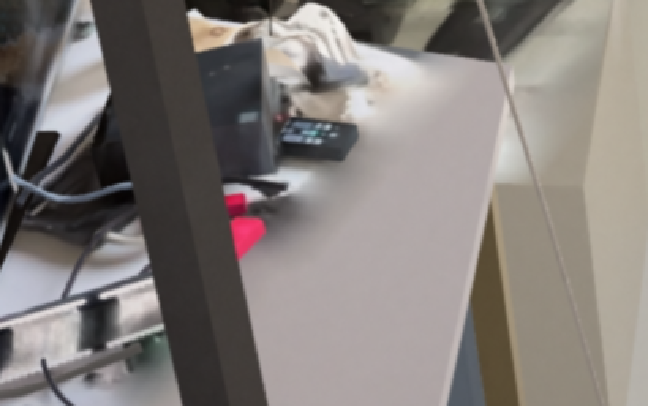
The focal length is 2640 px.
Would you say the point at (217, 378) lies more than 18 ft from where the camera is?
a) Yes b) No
b)
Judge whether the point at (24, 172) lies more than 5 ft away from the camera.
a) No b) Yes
b)
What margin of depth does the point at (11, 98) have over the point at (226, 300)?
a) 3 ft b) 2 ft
b)
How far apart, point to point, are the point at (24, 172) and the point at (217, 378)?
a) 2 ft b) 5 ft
a)
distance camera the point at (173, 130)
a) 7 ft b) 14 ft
a)
